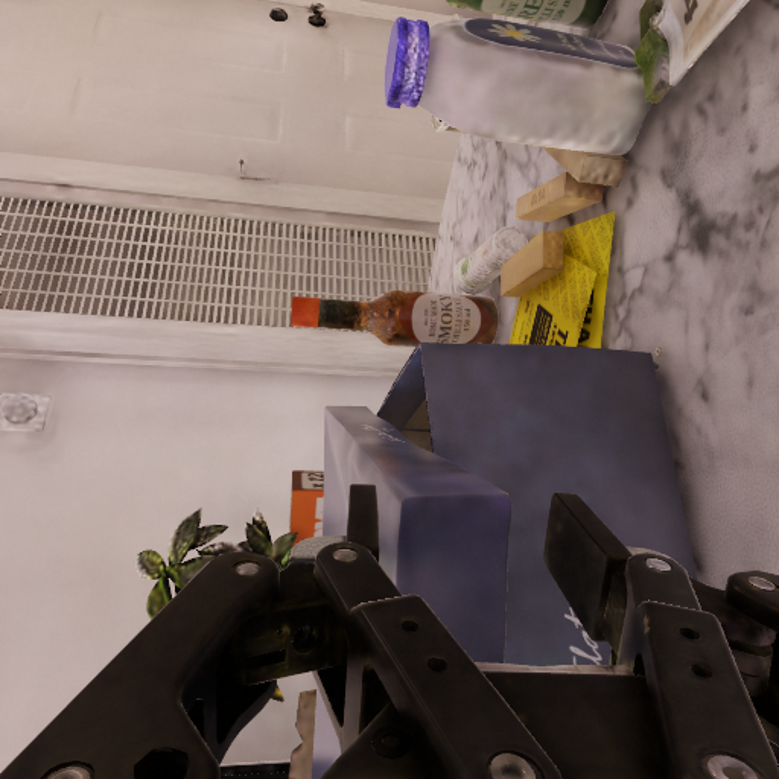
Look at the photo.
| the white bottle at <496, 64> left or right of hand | right |
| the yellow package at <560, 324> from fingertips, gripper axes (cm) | right 10.5, up 2.5, forward 22.7 |
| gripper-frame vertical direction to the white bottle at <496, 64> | up |
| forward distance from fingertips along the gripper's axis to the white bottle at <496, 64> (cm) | 15.5 |
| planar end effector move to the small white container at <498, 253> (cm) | right 8.1, up 7.0 |
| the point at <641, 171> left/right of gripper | right |
